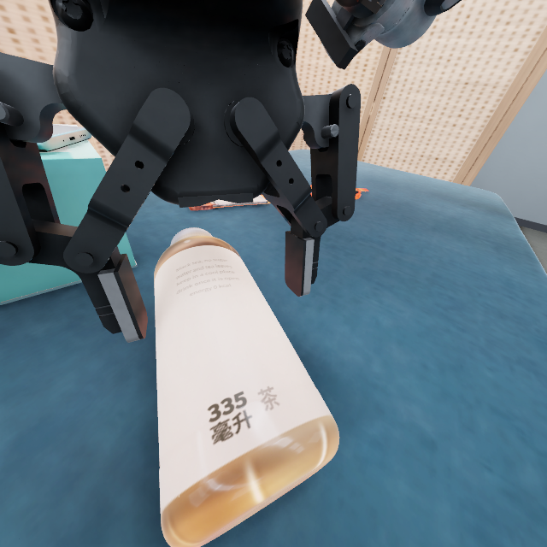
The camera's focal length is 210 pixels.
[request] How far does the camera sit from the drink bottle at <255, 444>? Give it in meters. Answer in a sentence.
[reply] The z-distance from the camera to the drink bottle at <255, 444> is 0.062m.
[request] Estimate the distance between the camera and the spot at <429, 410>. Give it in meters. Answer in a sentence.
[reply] From the lens, the spot at <429, 410> is about 0.137m away.
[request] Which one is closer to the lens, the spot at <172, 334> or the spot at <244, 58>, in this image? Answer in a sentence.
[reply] Measured from the camera, the closer of the spot at <172, 334> and the spot at <244, 58> is the spot at <244, 58>.
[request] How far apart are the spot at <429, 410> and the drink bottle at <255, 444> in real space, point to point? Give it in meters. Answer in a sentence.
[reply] The drink bottle at <255, 444> lies at a distance from the spot at <429, 410> of about 0.136m.
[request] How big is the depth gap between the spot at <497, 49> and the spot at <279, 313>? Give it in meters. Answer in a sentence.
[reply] The camera's distance to the spot at <497, 49> is greater than its distance to the spot at <279, 313> by 0.515m.
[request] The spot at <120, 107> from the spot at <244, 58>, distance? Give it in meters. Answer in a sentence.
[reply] Measured point to point, the spot at <120, 107> and the spot at <244, 58> are 0.044m apart.
